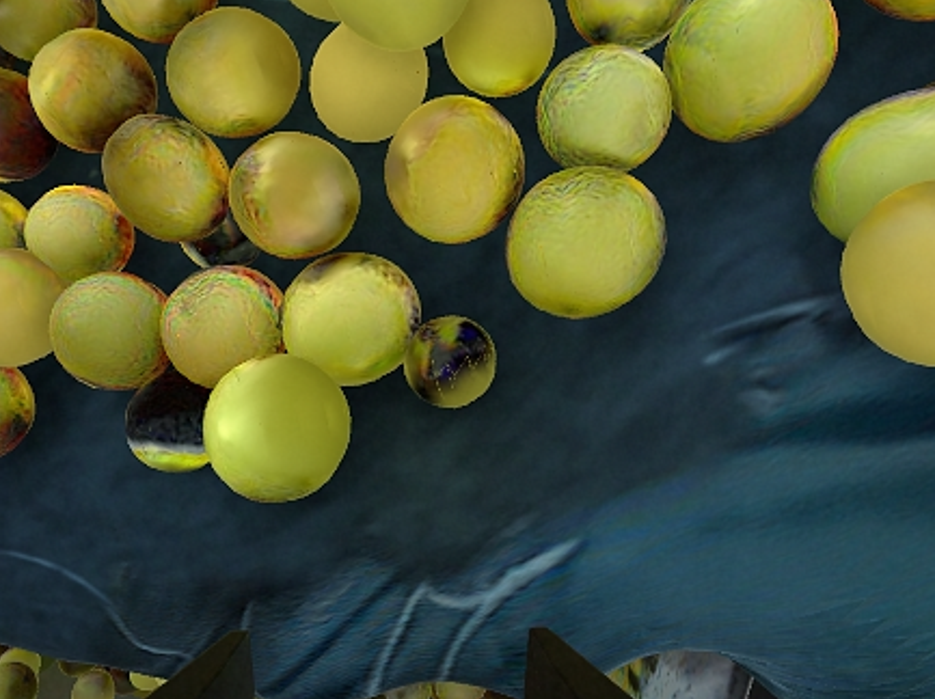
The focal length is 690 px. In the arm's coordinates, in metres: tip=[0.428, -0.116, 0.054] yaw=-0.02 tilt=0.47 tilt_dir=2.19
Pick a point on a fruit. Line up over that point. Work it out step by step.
Fruit: at (294, 423)
Where the gripper would land: (448, 593)
Gap right in the image ≈ -0.035 m
Gap up in the image ≈ 0.036 m
Image right, in the arm's axes = (cos(yaw), sin(yaw)) = (cos(-0.02), sin(-0.02)) = (1.000, -0.020)
Image up, in the arm's axes = (-sin(yaw), cos(yaw)) = (0.020, 1.000)
Move = gap right × image right + gap up × image up = -0.035 × (1.000, -0.020) + 0.036 × (0.020, 1.000) = (-0.034, 0.037) m
Target = tip + move = (0.428, -0.116) + (-0.034, 0.037) = (0.394, -0.079) m
Distance to move = √((-0.034)² + 0.037²) = 0.050 m
Lined up before moving (within 0.02 m)? 0.050 ≥ 0.02, so no
